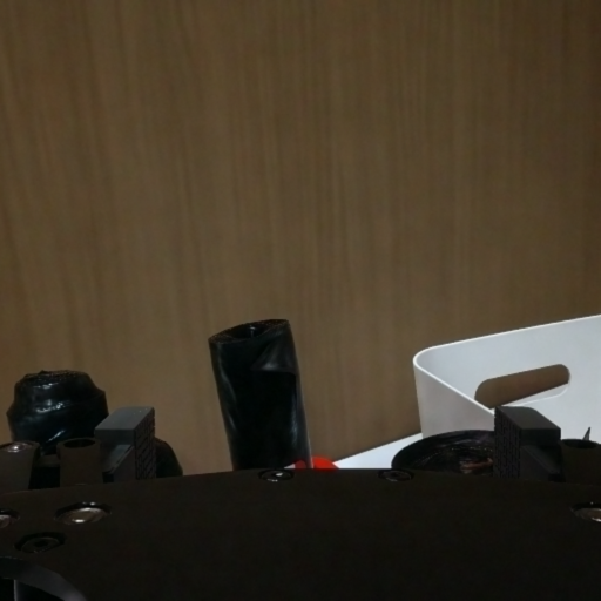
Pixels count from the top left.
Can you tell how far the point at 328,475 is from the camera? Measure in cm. ~9.4 cm
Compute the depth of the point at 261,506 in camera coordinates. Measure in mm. ~83 mm
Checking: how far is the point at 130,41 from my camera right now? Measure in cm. ~43.0 cm
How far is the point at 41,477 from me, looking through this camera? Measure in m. ~0.118 m
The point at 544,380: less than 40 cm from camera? nope
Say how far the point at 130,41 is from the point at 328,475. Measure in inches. ~15.7 in
